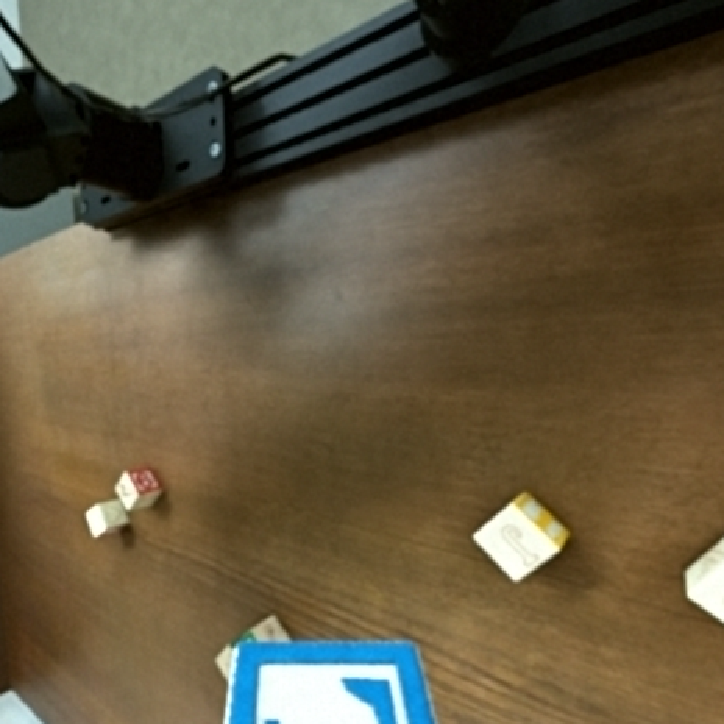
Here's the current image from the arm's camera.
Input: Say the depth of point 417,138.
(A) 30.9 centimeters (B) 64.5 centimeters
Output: (A)
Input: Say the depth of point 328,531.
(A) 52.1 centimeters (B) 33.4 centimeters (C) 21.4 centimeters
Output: (B)
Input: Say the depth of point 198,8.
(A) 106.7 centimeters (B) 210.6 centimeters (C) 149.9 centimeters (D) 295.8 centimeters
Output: (C)
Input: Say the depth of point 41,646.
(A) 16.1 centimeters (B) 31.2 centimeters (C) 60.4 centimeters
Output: (C)
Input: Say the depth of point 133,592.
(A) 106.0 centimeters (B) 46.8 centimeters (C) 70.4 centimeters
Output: (B)
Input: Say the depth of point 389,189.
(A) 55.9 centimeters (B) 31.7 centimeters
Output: (B)
